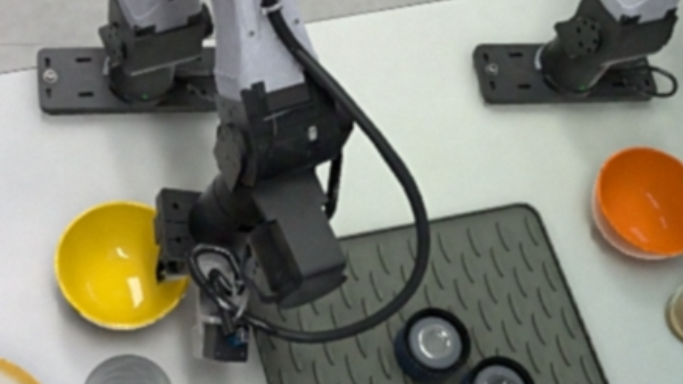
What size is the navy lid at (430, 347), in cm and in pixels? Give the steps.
True size ~ 7.1 cm
Edges: (405, 373), (459, 318)
Size in pixels = sqrt((459 - 405)**2 + (373 - 318)**2) = 77 px
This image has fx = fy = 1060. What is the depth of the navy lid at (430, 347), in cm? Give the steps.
Distance from the camera = focal length * true size / size in pixels = 1060 * 7.1 / 77 = 97.7 cm
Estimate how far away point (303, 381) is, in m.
0.958
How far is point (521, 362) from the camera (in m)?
1.003
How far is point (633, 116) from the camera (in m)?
1.154
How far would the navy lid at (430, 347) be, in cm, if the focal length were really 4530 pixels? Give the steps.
Distance from the camera = focal length * true size / size in pixels = 4530 * 7.1 / 77 = 417.7 cm
